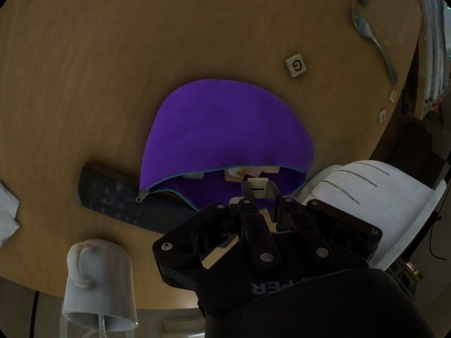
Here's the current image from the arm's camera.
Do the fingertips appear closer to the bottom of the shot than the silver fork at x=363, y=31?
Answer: Yes.
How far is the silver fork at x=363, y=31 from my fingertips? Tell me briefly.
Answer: roughly 246 millimetres
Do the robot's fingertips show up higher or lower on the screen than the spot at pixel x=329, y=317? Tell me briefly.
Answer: In the picture, the robot's fingertips appear higher than the spot at pixel x=329, y=317.
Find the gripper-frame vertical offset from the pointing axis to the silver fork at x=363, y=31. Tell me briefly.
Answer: Shift 192 millimetres up.
